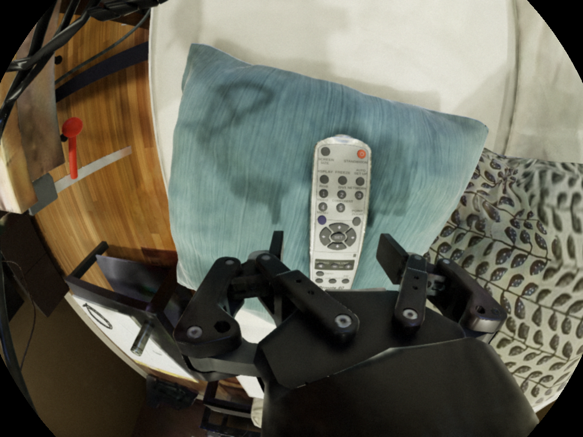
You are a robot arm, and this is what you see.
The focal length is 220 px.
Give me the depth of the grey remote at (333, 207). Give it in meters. I'd say 0.170 m.
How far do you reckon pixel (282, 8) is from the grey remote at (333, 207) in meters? Looks like 0.275 m.
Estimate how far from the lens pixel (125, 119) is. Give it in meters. Depth: 0.733 m.
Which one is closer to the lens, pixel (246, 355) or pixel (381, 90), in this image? Pixel (246, 355) is the nearer one.
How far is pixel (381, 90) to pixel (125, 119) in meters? It's about 1.032 m.
